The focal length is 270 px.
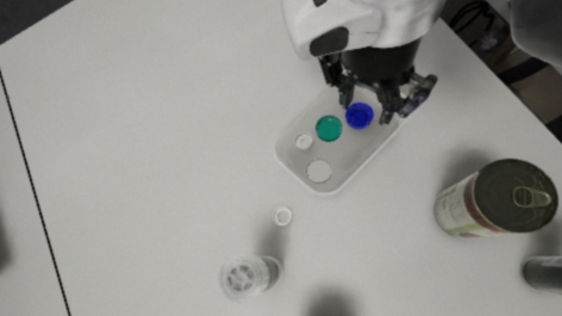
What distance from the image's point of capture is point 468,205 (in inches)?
10.62

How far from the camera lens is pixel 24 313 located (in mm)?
418

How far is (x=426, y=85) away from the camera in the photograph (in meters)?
0.293

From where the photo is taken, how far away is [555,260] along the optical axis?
10.68 inches

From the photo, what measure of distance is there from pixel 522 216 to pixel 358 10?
0.245 metres

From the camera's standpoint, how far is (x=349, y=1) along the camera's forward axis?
21.2cm

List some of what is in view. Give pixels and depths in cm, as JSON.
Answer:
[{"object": "tin can", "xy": [517, 193], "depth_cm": 25.7}]

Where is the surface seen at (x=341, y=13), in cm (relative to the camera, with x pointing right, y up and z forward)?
(4.6, 10.0, 21.3)

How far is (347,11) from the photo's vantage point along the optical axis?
0.693 ft

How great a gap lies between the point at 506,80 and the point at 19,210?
0.851m

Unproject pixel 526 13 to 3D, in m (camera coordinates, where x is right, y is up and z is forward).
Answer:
(0.109, 0.060, 0.124)

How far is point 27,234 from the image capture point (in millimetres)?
469

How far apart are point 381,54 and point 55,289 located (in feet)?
1.870

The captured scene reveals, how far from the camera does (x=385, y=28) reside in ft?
0.706
